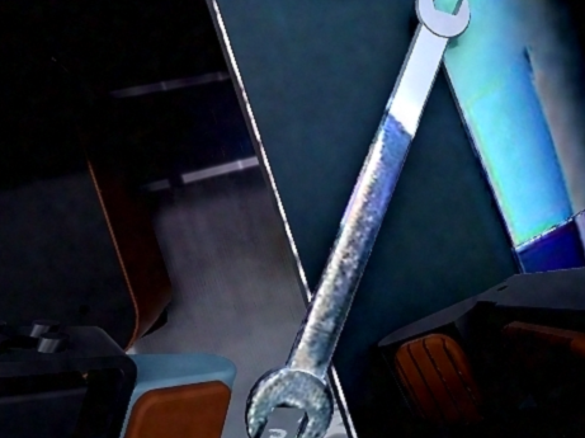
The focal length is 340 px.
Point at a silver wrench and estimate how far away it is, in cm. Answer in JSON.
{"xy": [339, 283], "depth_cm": 8.6}
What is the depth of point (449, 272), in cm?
9.9
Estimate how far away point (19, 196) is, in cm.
44.4
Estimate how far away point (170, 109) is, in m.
0.744
